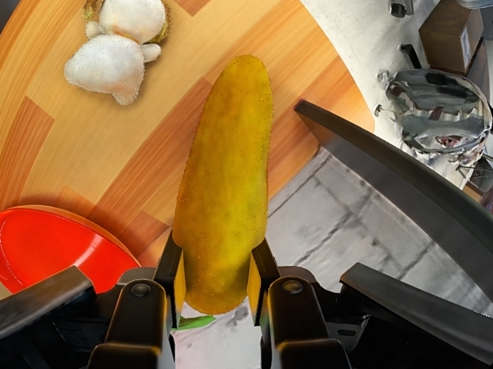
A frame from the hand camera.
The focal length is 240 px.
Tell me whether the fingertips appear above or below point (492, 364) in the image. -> above
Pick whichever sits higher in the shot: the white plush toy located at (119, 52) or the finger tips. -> the white plush toy located at (119, 52)
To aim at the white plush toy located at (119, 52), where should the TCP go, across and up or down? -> left 4.5cm, up 8.7cm
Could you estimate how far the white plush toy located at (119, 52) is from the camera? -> 9.4cm
